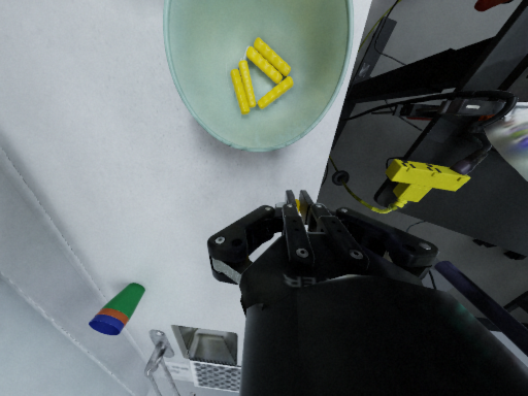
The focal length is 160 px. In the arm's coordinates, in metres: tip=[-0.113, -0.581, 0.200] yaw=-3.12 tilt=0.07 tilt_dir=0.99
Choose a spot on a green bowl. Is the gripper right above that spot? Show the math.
Green bowl: pixel (200, 24)
Where the gripper would land: (287, 167)
Offset right in the image: about -0.104 m
Offset up in the image: about 0.163 m
Image right, in the arm's axes = (cos(yaw), sin(yaw)) = (cos(-3.12), sin(-3.12)) = (-1.000, -0.022)
Image up, in the arm's axes = (-sin(yaw), cos(yaw)) = (0.022, -1.000)
Move = offset right * image right + offset up * image up = -0.104 * (-1.000, -0.022) + 0.163 * (0.022, -1.000) = (0.108, -0.161) m
Goal = tip + move = (-0.113, -0.581) + (0.108, -0.161) = (-0.005, -0.742) m
Distance to move = sqrt(0.108^2 + (-0.161)^2) = 0.194 m
Lined up (within 0.02 m)? 0.194 >= 0.02, so no
